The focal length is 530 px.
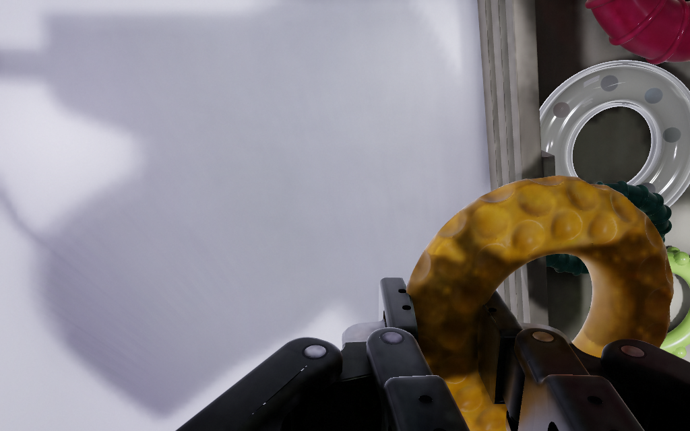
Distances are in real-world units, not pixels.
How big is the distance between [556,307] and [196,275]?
0.20 metres

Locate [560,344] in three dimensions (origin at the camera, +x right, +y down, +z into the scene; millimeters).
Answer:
(49, 29, 120)

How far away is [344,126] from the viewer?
0.884ft

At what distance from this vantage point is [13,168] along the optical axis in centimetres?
27.4

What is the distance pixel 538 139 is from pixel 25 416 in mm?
328

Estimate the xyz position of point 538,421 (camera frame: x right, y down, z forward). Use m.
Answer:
(0.039, 0.041, 0.105)

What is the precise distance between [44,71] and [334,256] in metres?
0.17

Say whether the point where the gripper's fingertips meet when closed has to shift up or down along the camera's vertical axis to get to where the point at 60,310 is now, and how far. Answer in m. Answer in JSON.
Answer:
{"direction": "down", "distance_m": 0.025}

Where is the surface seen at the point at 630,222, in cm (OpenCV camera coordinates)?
(8.1, 0.2, 14.9)

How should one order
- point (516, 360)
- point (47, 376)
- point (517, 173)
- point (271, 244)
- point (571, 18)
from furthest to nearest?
1. point (47, 376)
2. point (271, 244)
3. point (571, 18)
4. point (517, 173)
5. point (516, 360)

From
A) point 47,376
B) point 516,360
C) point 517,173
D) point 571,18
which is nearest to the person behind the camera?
point 516,360

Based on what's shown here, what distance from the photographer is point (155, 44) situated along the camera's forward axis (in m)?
0.26

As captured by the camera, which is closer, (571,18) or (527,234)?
(527,234)

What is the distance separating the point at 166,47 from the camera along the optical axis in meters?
0.26

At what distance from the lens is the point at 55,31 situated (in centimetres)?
25.5

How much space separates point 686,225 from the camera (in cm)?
28.2

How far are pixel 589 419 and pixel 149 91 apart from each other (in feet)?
0.80

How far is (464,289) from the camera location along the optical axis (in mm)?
145

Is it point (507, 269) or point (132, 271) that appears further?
point (132, 271)

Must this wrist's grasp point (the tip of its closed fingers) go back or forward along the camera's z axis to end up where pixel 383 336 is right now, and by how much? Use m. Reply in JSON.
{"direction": "back", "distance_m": 0.047}

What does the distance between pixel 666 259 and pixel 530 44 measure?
9.7 centimetres

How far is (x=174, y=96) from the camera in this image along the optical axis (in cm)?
26.5

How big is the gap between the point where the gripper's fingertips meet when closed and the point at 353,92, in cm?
13.3

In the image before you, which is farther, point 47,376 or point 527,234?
point 47,376

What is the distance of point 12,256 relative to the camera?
11.34 inches

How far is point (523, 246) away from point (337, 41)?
157 millimetres

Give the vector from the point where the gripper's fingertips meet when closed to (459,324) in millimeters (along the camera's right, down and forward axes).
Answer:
(4, 1, -23)
